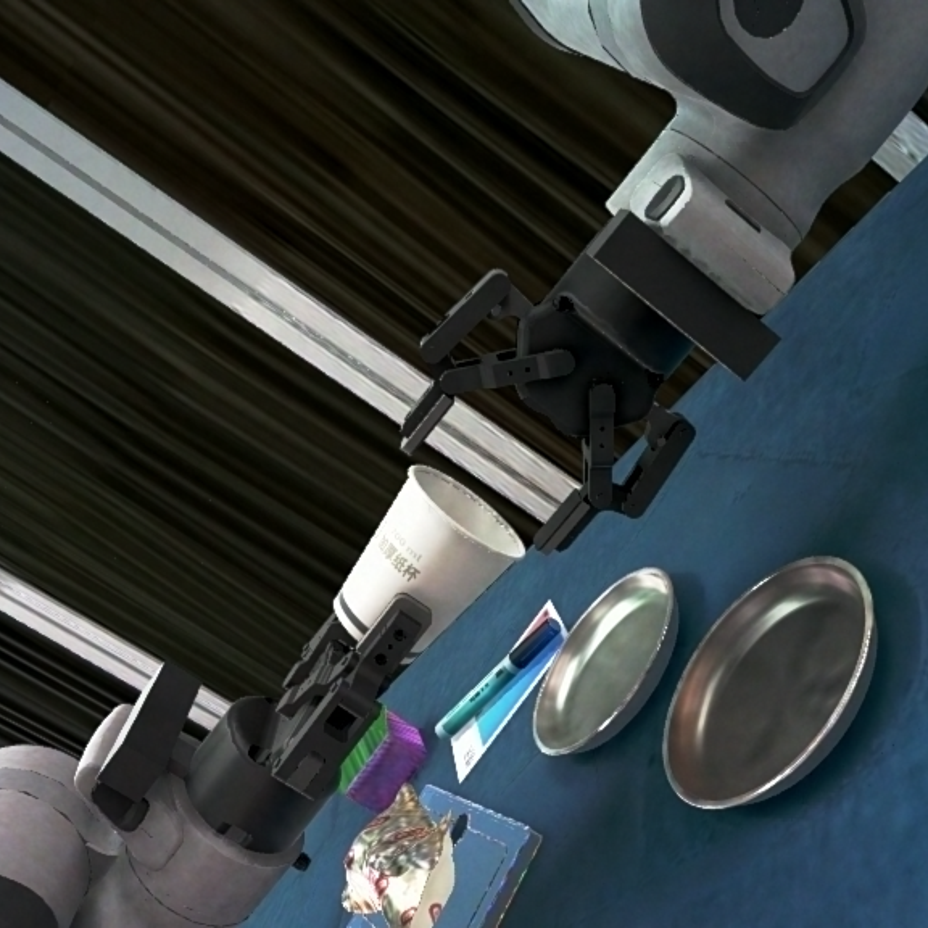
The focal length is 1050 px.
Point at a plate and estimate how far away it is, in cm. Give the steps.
Pixel: (579, 679)
Endpoints: (549, 754), (668, 575)
Size in pixels = sqrt((668 - 549)^2 + (754 - 575)^2) = 215 px
Physical size: about 13.3 cm
Distance = focal length * physical size / size in pixels = 1050 * 13.3 / 215 = 65.0 cm
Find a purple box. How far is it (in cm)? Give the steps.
Pixel: (403, 762)
Endpoints: (363, 807), (411, 726)
Size in pixels = sqrt((411 - 363)^2 + (807 - 726)^2) = 94 px
Physical size: about 8.1 cm
Distance = focal length * physical size / size in pixels = 1050 * 8.1 / 94 = 90.5 cm
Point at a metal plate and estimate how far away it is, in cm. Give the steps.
Pixel: (785, 698)
Endpoints: (694, 805), (853, 565)
Size in pixels = sqrt((853 - 694)^2 + (805 - 565)^2) = 288 px
Physical size: about 13.3 cm
Distance = focal length * physical size / size in pixels = 1050 * 13.3 / 288 = 48.5 cm
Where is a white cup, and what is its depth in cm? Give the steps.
Pixel: (439, 532)
Endpoints: (370, 539), (475, 599)
Size in pixels = sqrt((475 - 370)^2 + (599 - 539)^2) = 121 px
Physical size: about 6.2 cm
Distance = focal length * physical size / size in pixels = 1050 * 6.2 / 121 = 53.8 cm
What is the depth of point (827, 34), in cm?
43.9
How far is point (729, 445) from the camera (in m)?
0.741
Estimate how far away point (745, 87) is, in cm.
44.4
